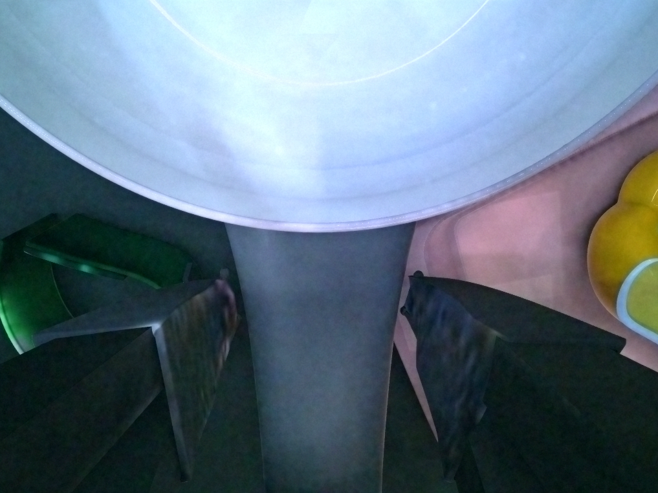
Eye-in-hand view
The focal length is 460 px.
* **camera-to-spot at x=393, y=107 distance:** 8.5 cm
* **the spot at x=518, y=50 z-depth:** 7.9 cm
* **the spot at x=101, y=132 to the spot at x=393, y=107 straight line:** 5.0 cm
* **the spot at x=112, y=40 to the spot at x=27, y=248 dist:** 4.7 cm
